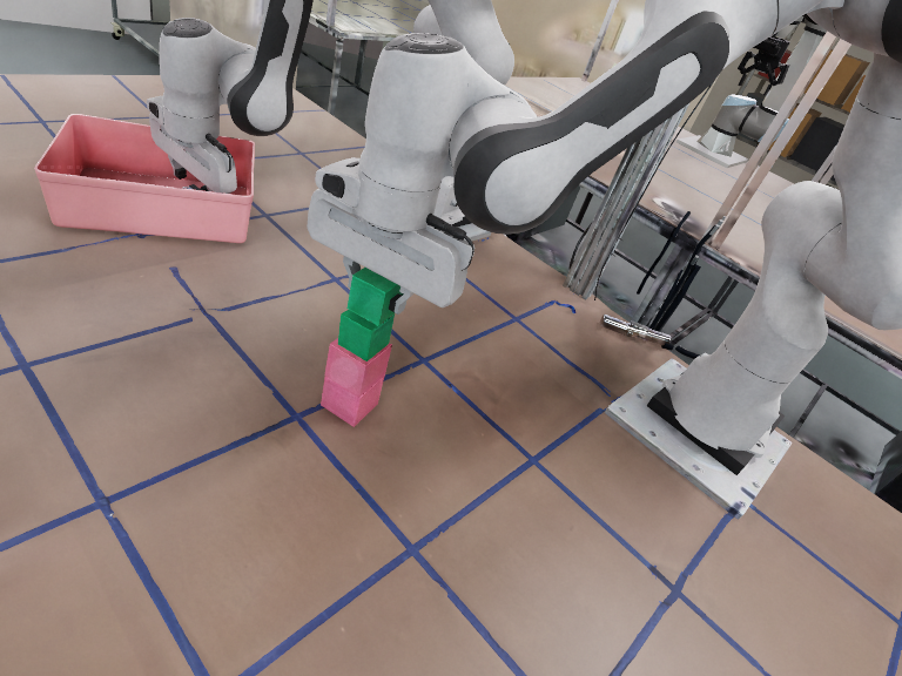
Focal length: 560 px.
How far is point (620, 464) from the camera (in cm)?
85.8
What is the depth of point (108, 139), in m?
1.07
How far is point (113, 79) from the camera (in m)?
1.44
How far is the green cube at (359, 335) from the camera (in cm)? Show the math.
Physical size ≈ 6.6 cm
Endpoints: (339, 333), (389, 339)
Apparent size = √((389 − 339)² + (339 − 333)²) = 50 px
Distance from the camera = focal length × physical size ÷ apparent size = 560 × 6.6 ÷ 50 = 73.9 cm
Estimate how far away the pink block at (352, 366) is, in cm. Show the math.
Physical size ≈ 8.0 cm
Endpoints: (326, 362), (385, 372)
Apparent size = √((385 − 326)² + (372 − 362)²) = 60 px
Distance from the camera = focal length × physical size ÷ apparent size = 560 × 8.0 ÷ 60 = 74.7 cm
